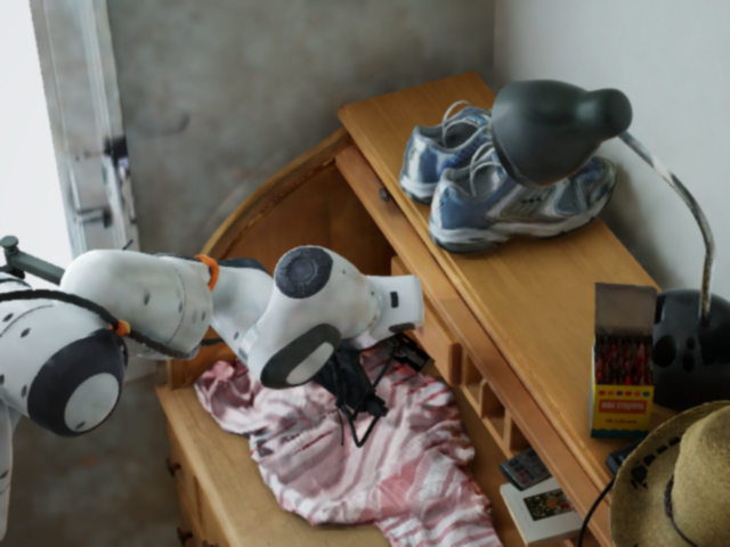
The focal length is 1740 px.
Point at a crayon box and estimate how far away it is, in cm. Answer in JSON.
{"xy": [635, 320], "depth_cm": 197.8}
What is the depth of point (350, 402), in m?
2.17
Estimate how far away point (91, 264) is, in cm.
181.2
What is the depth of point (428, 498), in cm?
246.6
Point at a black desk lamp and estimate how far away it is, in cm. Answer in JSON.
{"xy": [574, 127], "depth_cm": 185.9}
